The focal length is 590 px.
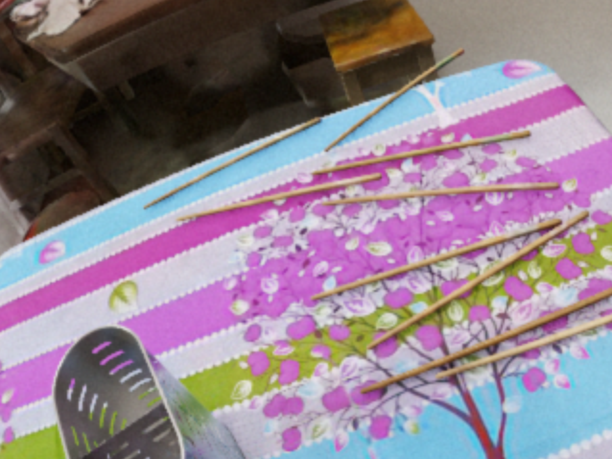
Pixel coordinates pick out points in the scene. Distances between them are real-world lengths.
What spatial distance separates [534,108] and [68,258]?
56.5 centimetres

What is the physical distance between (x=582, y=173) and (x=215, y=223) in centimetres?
37.7

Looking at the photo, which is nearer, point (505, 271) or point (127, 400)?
point (127, 400)

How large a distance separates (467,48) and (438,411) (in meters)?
1.762

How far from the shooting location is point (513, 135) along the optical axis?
57.4 cm

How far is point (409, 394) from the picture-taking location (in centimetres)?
42.9

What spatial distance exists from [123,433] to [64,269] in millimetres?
383

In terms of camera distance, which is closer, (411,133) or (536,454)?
(536,454)

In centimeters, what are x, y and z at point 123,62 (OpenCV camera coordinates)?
(-40.2, -37.0, 123.2)

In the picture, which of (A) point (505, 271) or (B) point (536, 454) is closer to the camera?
(B) point (536, 454)

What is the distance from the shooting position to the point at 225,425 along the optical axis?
459 millimetres

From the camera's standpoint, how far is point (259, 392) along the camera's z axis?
18.60 inches

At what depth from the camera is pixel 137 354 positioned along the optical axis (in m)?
0.404

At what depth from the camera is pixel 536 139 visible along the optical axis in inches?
22.47

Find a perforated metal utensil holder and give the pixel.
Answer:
[175,446]

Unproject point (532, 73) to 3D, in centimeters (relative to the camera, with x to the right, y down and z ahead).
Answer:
(26.0, -18.9, 64.6)

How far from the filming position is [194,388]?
1.626ft

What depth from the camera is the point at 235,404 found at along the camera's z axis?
1.551 ft
